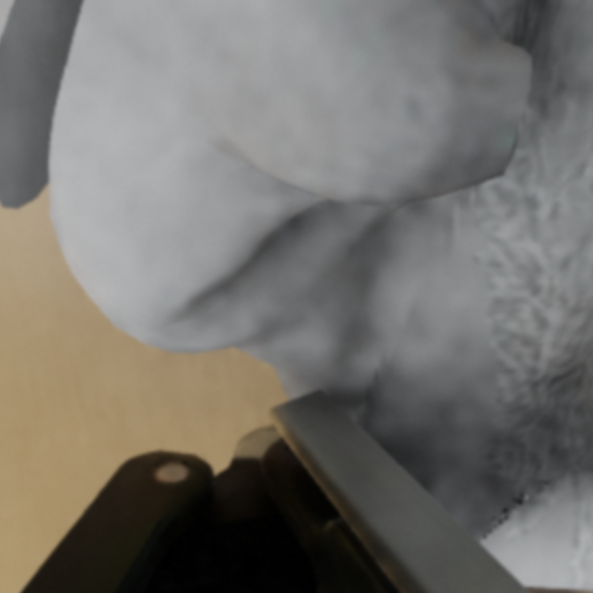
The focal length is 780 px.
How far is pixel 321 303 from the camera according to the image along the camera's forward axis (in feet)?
0.342

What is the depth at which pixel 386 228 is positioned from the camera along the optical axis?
0.353 feet

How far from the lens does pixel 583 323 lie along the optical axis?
111mm

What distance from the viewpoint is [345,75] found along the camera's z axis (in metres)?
0.059

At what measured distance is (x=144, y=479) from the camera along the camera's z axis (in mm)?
117

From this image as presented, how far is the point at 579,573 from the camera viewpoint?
0.533 ft

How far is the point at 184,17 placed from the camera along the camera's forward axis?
0.227 feet

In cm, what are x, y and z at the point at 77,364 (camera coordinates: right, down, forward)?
(-5.9, 1.7, 22.5)

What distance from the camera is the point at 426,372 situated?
124 mm

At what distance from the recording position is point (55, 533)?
0.243 meters

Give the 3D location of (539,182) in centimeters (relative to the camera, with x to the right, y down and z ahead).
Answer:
(3.0, -1.4, 9.2)

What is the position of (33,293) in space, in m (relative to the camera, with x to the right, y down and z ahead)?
(-0.070, -0.002, 0.219)
